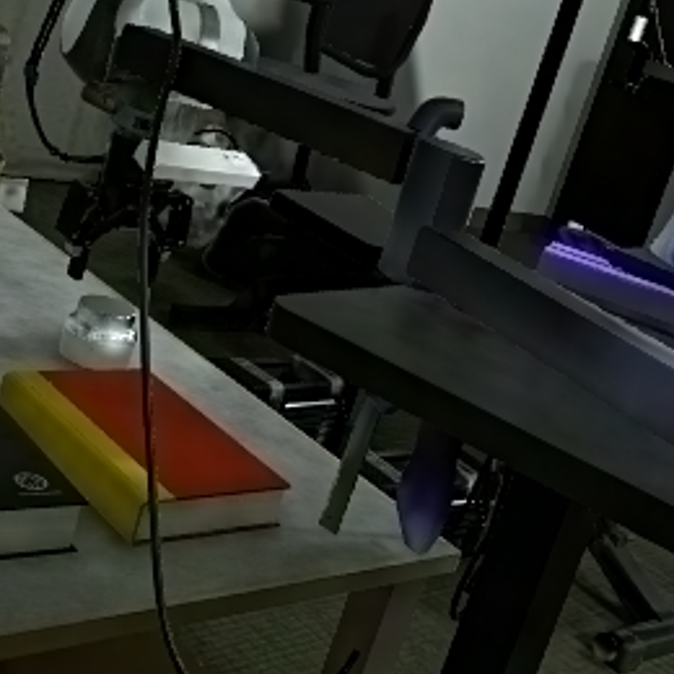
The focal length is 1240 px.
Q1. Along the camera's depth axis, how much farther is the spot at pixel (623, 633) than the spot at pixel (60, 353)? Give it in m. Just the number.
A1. 0.68

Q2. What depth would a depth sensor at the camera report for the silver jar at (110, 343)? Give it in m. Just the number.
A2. 1.33

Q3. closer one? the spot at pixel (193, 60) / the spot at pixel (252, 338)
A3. spot at pixel (193, 60)

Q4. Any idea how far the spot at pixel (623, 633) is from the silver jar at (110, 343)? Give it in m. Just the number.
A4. 1.10

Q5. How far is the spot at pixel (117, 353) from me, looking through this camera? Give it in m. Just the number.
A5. 1.34

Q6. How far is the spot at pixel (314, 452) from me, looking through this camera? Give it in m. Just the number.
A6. 1.31

